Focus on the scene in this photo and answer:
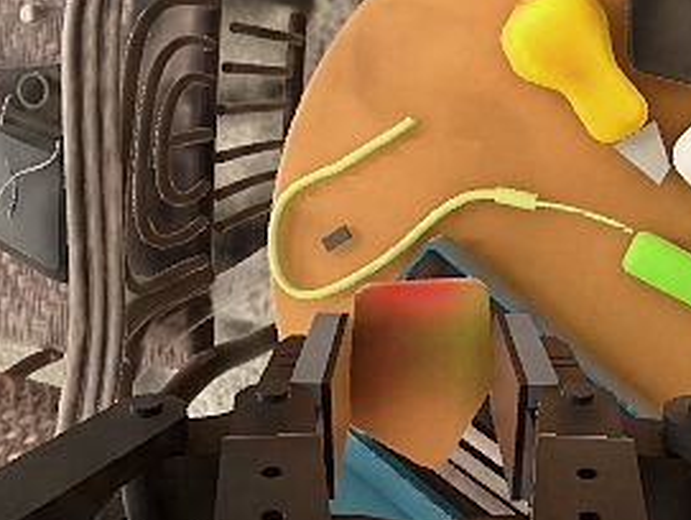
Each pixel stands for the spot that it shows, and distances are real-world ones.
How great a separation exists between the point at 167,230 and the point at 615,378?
2.114 feet

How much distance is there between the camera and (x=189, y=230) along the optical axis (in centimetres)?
79.6

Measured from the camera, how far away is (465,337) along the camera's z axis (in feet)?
0.505

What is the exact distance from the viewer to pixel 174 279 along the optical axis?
2.543 ft

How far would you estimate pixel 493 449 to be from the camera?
0.288 m

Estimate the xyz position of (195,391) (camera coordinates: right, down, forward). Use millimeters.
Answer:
(-156, 136, 799)

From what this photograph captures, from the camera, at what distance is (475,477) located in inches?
11.73

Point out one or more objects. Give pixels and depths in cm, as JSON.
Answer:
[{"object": "wicker chair", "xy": [118, 304], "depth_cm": 59.3}, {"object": "pentagonal block", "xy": [437, 340], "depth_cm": 15.4}]

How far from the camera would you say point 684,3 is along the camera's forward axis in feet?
0.816

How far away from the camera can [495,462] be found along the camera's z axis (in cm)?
29.4

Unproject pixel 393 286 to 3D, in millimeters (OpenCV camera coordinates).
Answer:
(9, 5, 151)

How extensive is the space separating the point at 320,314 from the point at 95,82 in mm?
483

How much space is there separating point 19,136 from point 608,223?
699mm

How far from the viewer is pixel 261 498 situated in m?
0.081

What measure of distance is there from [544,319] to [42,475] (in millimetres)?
224
